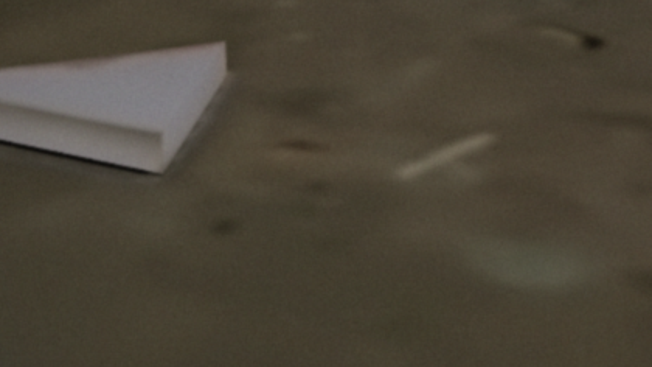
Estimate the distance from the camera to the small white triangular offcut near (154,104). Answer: I'd estimate 29.0 centimetres.
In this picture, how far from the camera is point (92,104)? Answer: Maybe 29.0 centimetres.
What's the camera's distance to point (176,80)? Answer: Somewhere near 30.1 centimetres.
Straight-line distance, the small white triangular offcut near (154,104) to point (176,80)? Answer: Somewhere around 1.5 centimetres.
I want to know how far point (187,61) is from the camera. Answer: That's 31.1 centimetres.
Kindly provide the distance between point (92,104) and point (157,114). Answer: Best guess: 1.9 centimetres.
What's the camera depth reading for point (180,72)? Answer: About 30.5 centimetres.
